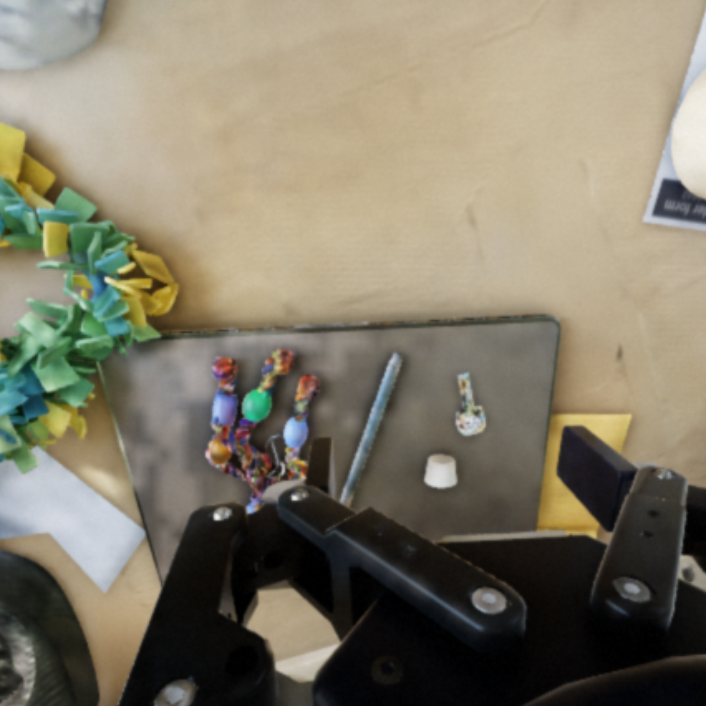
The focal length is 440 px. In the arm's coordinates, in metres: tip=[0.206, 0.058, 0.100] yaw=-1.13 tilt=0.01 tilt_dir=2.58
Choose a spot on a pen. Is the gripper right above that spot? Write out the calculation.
Pen: at (378, 415)
Going straight down, the gripper lands at: (398, 345)
Offset right in the image: about -0.017 m
Offset up in the image: about -0.054 m
Image right, in the arm's axes = (cos(yaw), sin(yaw)) = (cos(-1.13), sin(-1.13)) = (0.427, -0.904)
Image up, in the arm's axes = (-sin(yaw), cos(yaw)) = (0.904, 0.427)
Move = offset right * image right + offset up * image up = -0.017 * (0.427, -0.904) + (-0.054) * (0.904, 0.427) = (-0.056, -0.008) m
Target = tip + move = (0.206, 0.058) + (-0.056, -0.008) = (0.150, 0.050) m
Distance to move = sqrt((-0.056)^2 + (-0.008)^2) = 0.057 m
Lined up (within 0.02 m)? 0.057 >= 0.02, so no
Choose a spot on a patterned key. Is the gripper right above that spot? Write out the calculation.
Patterned key: at (469, 425)
Going straight down, the gripper lands at: (398, 345)
Offset right in the image: about 0.059 m
Offset up in the image: about -0.068 m
Image right, in the arm's axes = (cos(yaw), sin(yaw)) = (cos(-1.13), sin(-1.13)) = (0.427, -0.904)
Image up, in the arm's axes = (-sin(yaw), cos(yaw)) = (0.904, 0.427)
Move = offset right * image right + offset up * image up = 0.059 * (0.427, -0.904) + (-0.068) * (0.904, 0.427) = (-0.036, -0.082) m
Target = tip + move = (0.206, 0.058) + (-0.036, -0.082) = (0.170, -0.024) m
Distance to move = sqrt((-0.036)^2 + (-0.082)^2) = 0.090 m
Lined up (within 0.02 m)? 0.090 >= 0.02, so no
